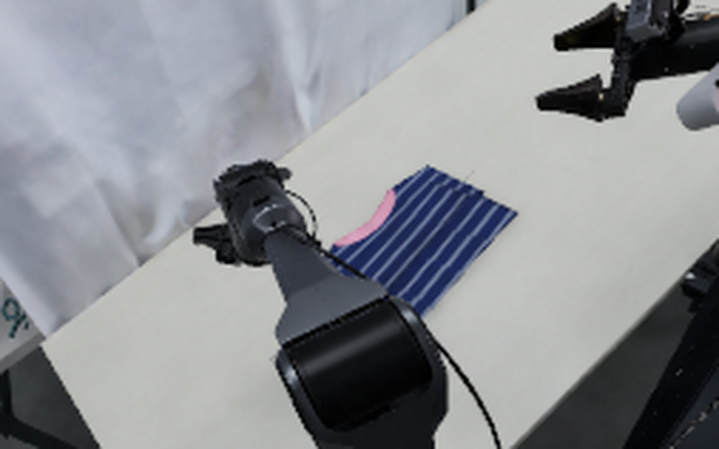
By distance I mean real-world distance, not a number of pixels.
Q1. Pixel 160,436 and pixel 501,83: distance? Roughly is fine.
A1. About 96 cm

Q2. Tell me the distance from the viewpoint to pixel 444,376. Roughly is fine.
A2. About 36 cm

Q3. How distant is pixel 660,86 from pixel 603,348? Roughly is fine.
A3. About 57 cm

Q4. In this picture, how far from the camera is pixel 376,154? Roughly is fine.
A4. About 119 cm

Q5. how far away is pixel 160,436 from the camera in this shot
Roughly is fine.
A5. About 82 cm

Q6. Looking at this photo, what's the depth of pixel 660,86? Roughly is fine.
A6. About 119 cm

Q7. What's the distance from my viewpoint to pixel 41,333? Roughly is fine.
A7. About 97 cm

